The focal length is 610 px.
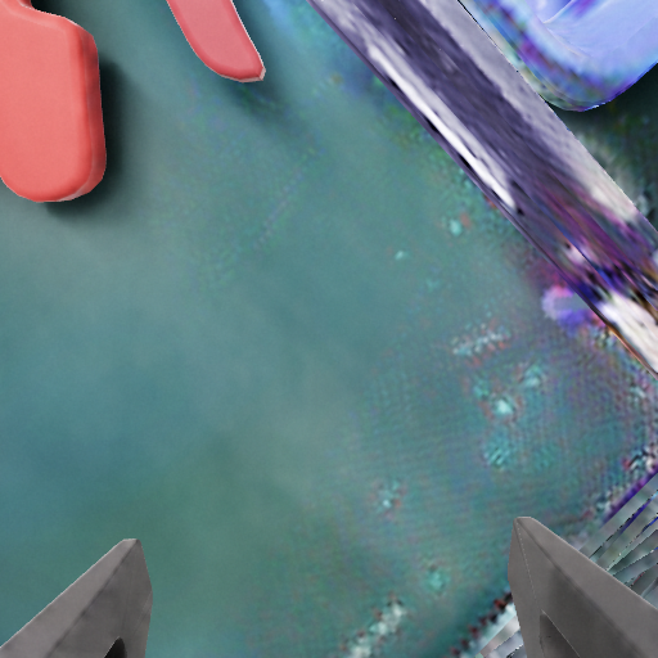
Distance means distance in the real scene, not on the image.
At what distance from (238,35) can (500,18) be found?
3.36 inches

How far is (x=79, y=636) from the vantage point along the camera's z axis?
3.01 inches

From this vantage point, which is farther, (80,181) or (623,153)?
(623,153)

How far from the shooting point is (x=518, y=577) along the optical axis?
0.101 meters

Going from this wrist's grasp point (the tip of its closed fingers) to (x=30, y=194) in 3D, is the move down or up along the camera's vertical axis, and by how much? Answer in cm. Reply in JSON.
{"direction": "up", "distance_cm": 8.2}

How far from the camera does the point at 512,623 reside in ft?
0.823

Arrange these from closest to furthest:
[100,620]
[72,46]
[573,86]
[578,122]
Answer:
[100,620]
[72,46]
[573,86]
[578,122]

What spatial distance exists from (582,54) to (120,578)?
8.33 inches

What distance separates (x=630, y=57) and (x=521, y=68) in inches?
1.52

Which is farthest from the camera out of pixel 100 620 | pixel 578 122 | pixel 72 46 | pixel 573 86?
pixel 578 122

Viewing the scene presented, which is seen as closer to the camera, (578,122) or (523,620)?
(523,620)

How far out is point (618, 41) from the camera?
0.690ft

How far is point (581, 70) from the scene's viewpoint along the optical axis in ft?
0.677

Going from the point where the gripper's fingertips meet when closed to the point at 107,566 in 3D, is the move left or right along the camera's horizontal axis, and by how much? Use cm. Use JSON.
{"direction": "left", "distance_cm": 3.3}

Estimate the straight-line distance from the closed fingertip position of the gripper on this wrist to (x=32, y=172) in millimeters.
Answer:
158

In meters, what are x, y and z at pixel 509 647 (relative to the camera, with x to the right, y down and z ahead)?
(0.072, 0.126, 0.242)

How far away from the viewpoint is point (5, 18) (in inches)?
7.22

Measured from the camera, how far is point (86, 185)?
202mm

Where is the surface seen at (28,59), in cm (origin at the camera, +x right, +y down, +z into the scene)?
(-9.2, -8.2, 18.6)

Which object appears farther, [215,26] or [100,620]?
[215,26]

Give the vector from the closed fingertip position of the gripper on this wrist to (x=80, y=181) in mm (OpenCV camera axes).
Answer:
(-80, -87, 92)

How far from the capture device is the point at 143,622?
0.101 metres

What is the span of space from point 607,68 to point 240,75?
0.124 meters

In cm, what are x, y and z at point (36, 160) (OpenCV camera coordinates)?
(-9.3, -5.4, 19.4)

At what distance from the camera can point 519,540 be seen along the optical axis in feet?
0.327

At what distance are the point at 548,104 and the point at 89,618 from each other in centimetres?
24.1
